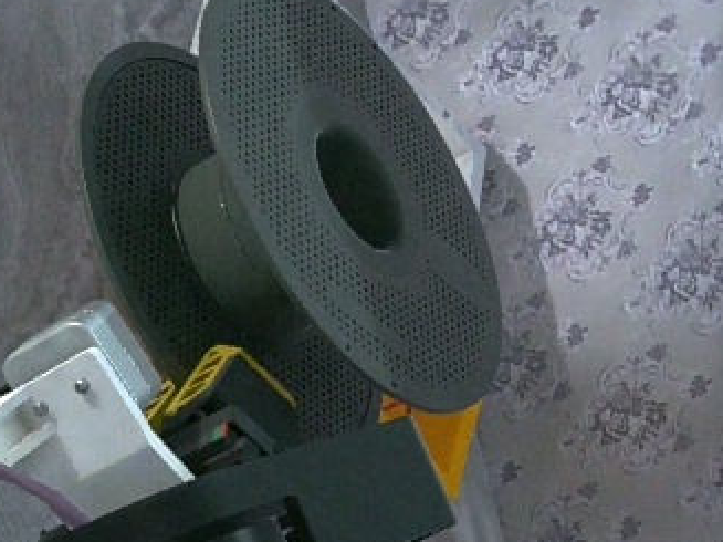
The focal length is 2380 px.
Tell me if the dark grey round spool at [385, 257] is beyond 80 inches from the camera. Answer: no
How far into the scene is the surface at [677, 538], counting from the camera (inches)? Roughly is fine. Answer: I'd estimate 51 inches.
More than 100 inches between the camera and the surface at [713, 540]? Answer: no
is the surface at [268, 244] further away than 10 inches from cam Answer: yes
What's nearer the camera in this picture, the surface at [352, 344] or the surface at [58, 29]? Answer: That would be the surface at [352, 344].
